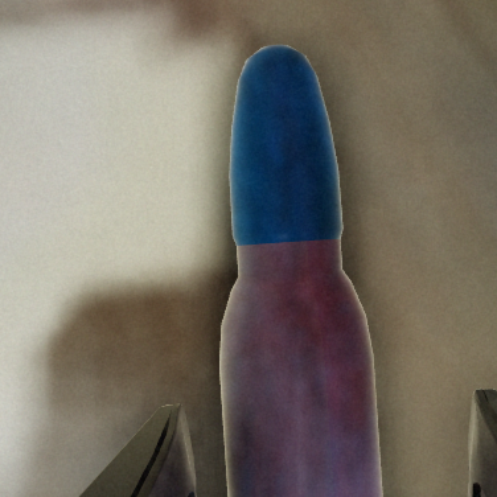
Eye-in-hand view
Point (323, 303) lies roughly 20 mm from the fingertips.
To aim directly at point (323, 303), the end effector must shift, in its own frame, up.
